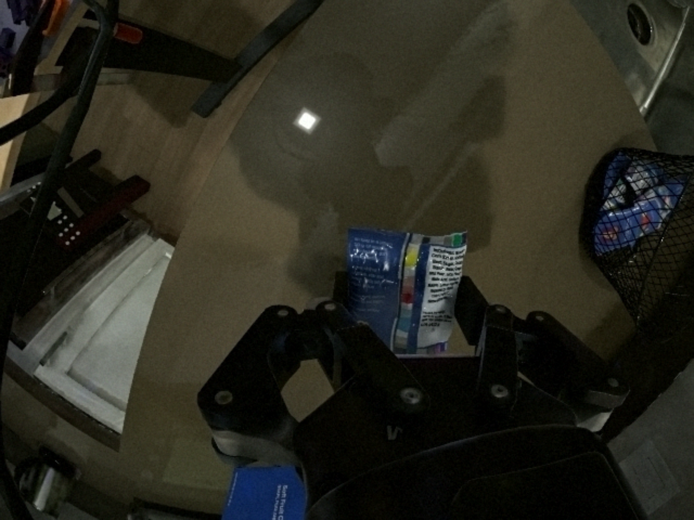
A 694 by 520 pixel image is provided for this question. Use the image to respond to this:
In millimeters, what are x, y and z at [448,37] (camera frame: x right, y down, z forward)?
(72, -158, 172)

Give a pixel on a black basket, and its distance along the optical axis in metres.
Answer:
[663, 235], 0.126 metres

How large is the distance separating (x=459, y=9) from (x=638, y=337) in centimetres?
53.0

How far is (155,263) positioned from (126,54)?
31.48 inches

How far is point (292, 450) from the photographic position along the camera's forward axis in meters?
0.069

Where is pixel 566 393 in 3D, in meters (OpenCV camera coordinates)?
(0.076, 0.047, 0.082)

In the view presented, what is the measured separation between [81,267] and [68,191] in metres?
0.331

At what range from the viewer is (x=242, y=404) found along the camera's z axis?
7.2 centimetres

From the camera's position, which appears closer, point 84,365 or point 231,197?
point 231,197

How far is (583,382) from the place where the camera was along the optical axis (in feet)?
0.246

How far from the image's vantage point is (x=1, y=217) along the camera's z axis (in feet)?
1.812

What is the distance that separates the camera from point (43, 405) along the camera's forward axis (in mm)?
377

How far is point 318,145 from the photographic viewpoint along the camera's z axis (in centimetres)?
20.8

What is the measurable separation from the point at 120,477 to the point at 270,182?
0.871 metres

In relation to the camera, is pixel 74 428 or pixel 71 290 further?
pixel 71 290

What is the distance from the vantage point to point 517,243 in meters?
0.250

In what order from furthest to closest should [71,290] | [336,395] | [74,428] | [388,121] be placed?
[71,290], [74,428], [388,121], [336,395]

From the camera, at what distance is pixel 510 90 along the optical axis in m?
0.190
